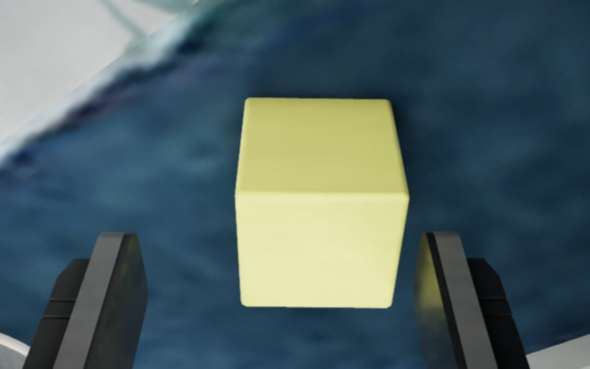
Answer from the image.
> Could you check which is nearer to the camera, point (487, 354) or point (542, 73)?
Point (487, 354).
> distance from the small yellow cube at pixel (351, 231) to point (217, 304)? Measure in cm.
8.0 cm.
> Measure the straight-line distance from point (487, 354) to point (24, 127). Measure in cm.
11.5 cm.
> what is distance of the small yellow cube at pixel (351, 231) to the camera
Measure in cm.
13.2 cm.
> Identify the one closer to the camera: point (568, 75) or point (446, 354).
Point (446, 354).
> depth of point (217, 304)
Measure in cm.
19.9 cm.
